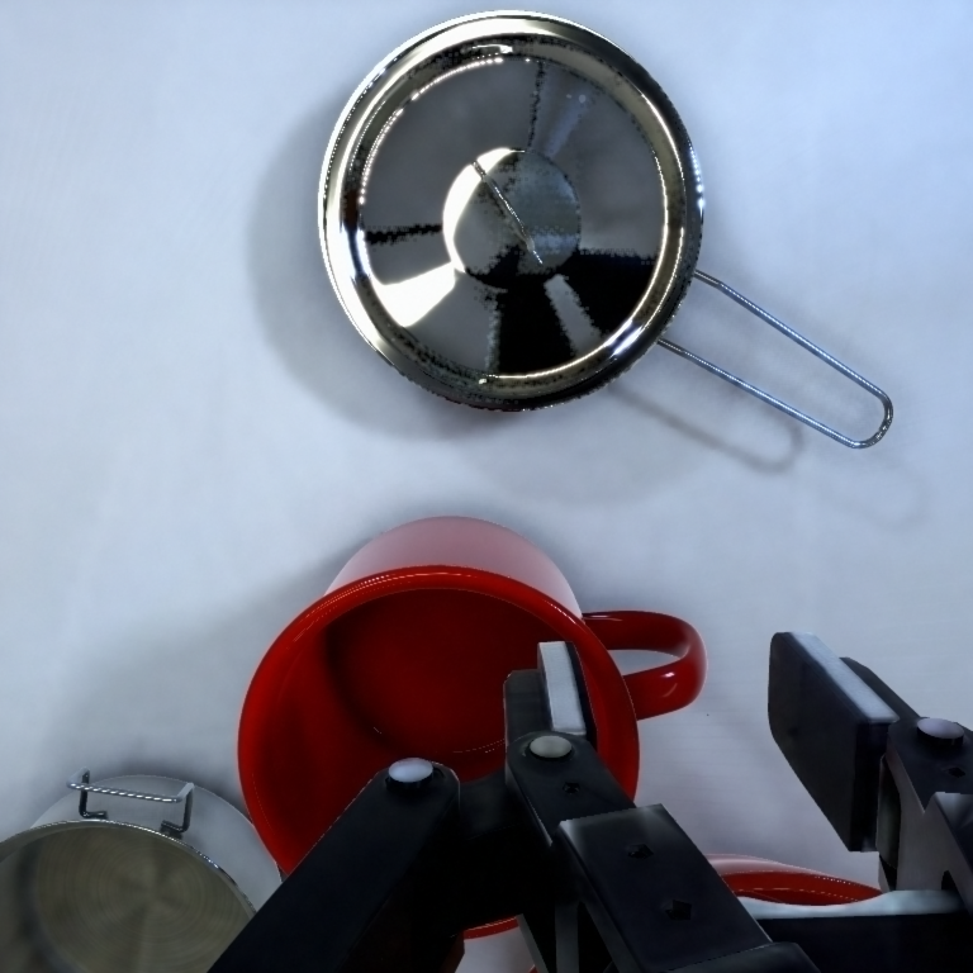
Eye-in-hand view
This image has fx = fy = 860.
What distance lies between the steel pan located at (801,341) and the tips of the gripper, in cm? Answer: 11.4 centimetres
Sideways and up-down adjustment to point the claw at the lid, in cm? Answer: 1.3 centimetres to the left, then 9.5 centimetres up
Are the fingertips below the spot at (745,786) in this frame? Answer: no
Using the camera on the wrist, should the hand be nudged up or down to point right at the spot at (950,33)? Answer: up
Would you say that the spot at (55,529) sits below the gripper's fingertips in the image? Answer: no
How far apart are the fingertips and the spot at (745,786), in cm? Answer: 14.3 centimetres
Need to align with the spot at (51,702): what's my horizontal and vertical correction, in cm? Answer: 17.4 centimetres to the left, then 5.6 centimetres down
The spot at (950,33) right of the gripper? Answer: yes
